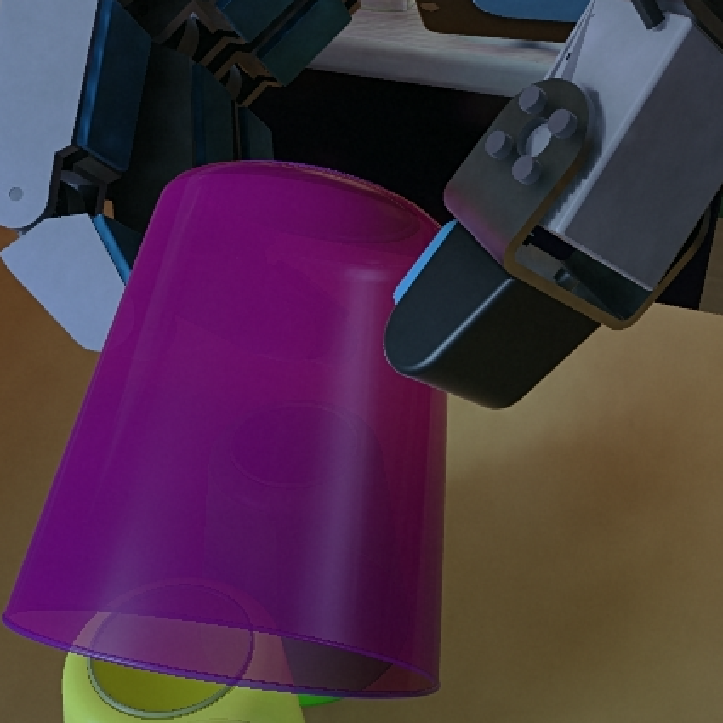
* **line length point <647, 130> to the purple plastic cup at <281, 514>:** 7.8 cm
* **depth of the purple plastic cup at <281, 514>:** 15.7 cm
* **point <555, 113> distance from lens:** 14.5 cm
* **closest between point <570, 587> and point <155, 131>:** point <155, 131>
* **lens-to-point <0, 363> distance:** 52.5 cm
* **farther item, point <650, 660> vs point <647, 130>:** point <650, 660>
* **point <444, 341> depth:** 15.9 cm
* **distance between point <570, 587> and point <444, 341>:** 26.6 cm
